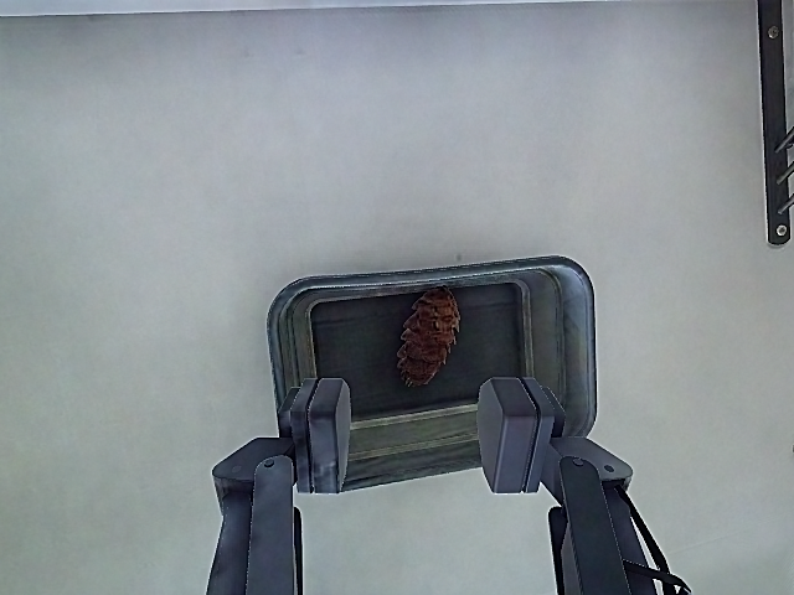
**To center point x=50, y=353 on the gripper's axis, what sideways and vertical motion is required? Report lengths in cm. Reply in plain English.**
The sideways and vertical offset from the gripper's axis to point x=50, y=353 is 21.0 centimeters to the left and 1.2 centimeters down.

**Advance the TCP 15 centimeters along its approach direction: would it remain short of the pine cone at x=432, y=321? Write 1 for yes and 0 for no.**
0

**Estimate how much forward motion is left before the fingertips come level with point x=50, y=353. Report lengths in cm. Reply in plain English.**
In the gripper's forward direction, the gap from the tips to point x=50, y=353 measures 5.9 centimeters.

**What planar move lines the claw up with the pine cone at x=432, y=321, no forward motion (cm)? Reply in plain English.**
Before approaching the pine cone at x=432, y=321, the arm must first move 1.4 centimeters to the right and 0.5 centimeters up.

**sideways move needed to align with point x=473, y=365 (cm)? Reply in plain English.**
The lateral move that lines the hand up with point x=473, y=365 is 4.7 centimeters to the right.

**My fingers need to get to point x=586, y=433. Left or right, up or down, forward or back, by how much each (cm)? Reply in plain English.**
The displacement from the fingertips to point x=586, y=433 in the end-effector frame is 9.8 centimeters to the right, 4.9 centimeters down and 3.5 centimeters forward.

